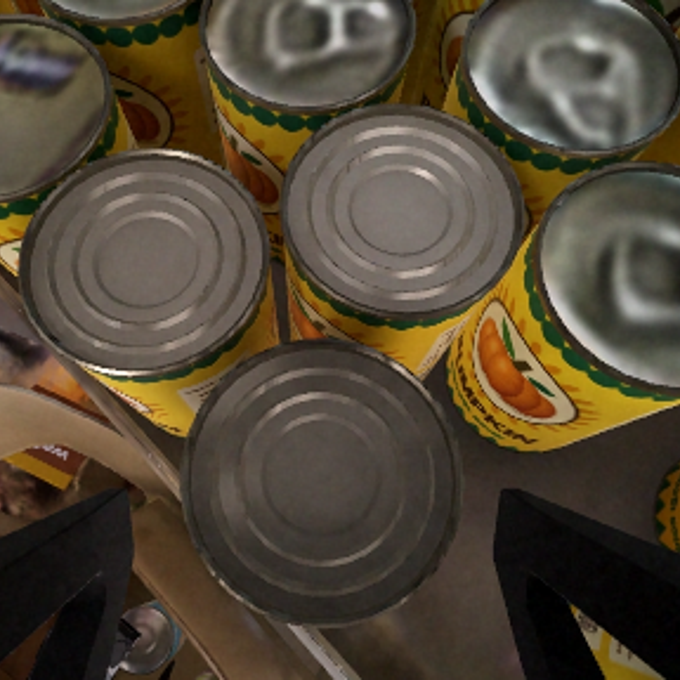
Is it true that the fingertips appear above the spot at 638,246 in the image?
No.
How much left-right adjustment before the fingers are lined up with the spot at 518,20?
Right by 2.1 inches.
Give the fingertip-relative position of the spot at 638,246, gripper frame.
Right by 2.8 inches, up by 1.5 inches and forward by 1.7 inches.
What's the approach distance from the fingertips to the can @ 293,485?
0.6 inches.
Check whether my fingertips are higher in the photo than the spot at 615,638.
Yes.
